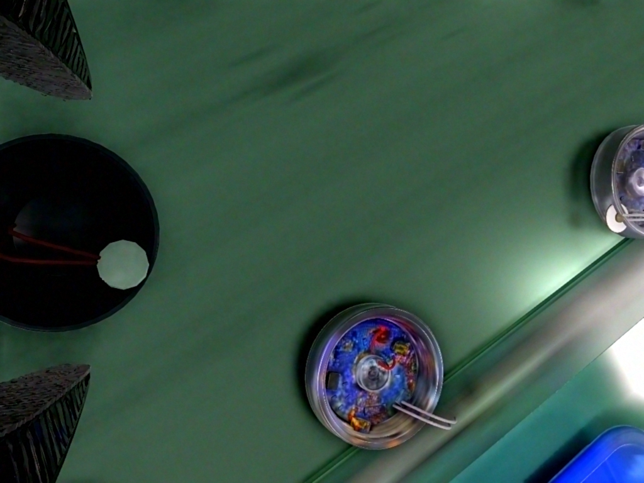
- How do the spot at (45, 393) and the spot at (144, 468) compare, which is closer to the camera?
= spot at (45, 393)
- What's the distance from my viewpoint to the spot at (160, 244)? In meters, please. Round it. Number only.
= 0.26
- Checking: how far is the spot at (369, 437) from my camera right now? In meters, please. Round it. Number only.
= 0.28
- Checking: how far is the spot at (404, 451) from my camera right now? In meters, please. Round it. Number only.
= 0.30
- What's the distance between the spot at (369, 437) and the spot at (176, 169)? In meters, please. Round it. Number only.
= 0.16
